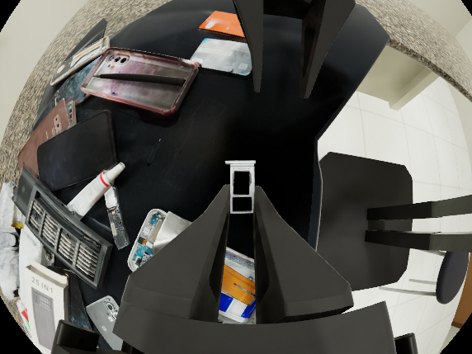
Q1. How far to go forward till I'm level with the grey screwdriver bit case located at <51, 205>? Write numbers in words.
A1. six millimetres

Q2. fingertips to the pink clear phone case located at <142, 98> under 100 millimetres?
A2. no

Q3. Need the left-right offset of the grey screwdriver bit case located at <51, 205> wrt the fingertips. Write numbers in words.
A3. left: two hundred forty-nine millimetres

